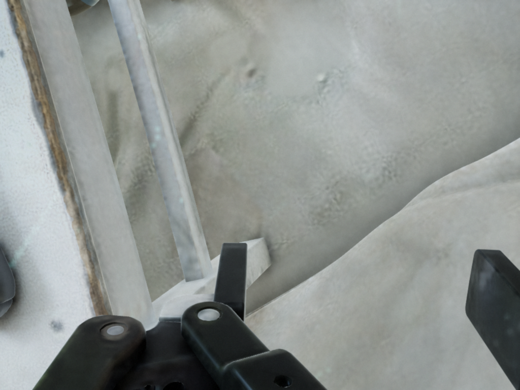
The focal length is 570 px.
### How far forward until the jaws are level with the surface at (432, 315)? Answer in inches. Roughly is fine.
5in.

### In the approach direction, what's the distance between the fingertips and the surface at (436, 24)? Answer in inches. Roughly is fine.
11in.

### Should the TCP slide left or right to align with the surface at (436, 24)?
Right.

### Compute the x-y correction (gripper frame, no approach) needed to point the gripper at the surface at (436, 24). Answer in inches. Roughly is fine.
4in to the right and 2in up.

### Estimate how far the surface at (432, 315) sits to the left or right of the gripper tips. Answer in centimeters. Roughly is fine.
7cm to the right.

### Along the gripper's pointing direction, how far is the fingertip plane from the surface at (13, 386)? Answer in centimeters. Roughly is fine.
6cm.

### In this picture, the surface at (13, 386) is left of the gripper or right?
Left.

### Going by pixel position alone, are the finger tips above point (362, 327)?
Yes.

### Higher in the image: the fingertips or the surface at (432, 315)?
The fingertips.

